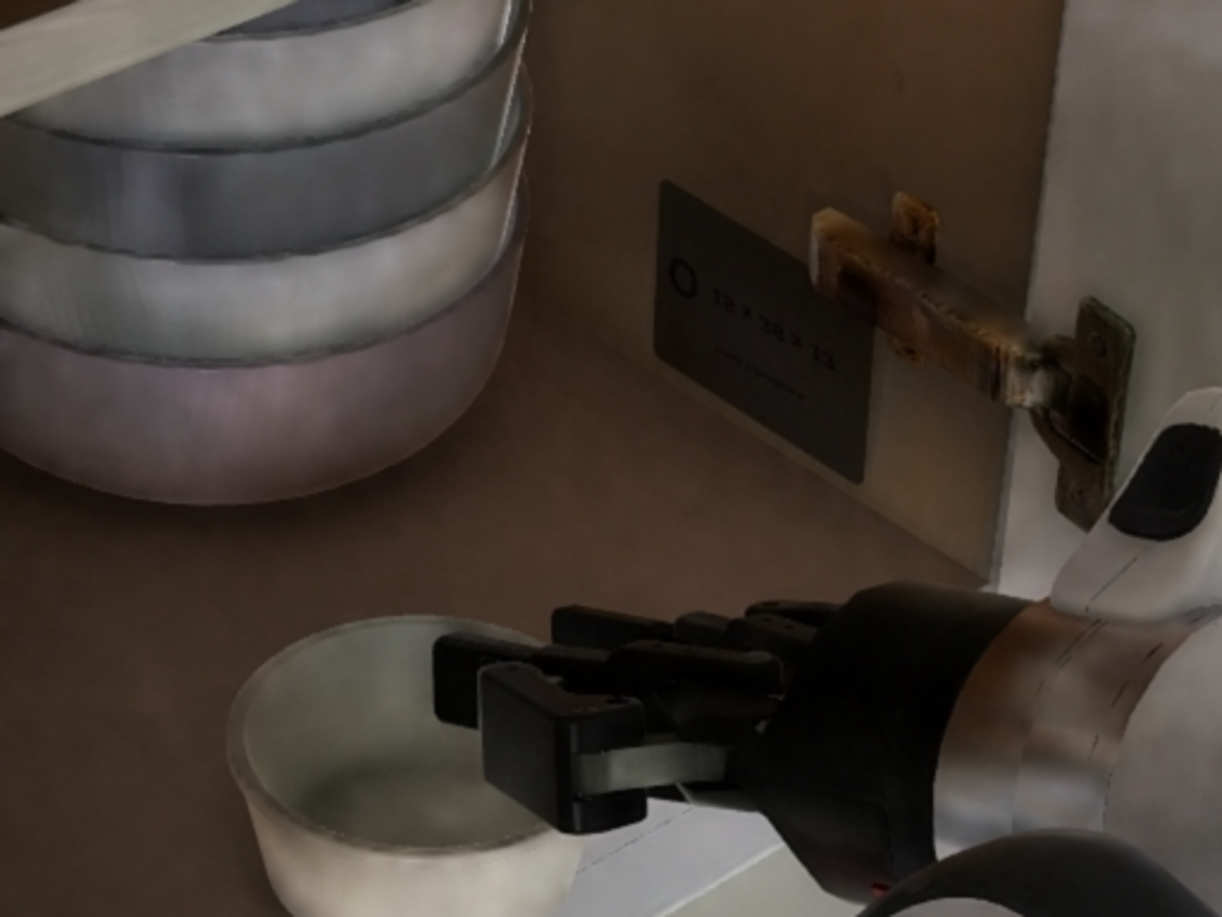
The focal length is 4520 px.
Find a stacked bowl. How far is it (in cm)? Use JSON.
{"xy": [142, 211], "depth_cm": 113.3}
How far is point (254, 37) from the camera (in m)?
1.10
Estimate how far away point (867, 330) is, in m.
1.21
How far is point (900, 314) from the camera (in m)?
1.17
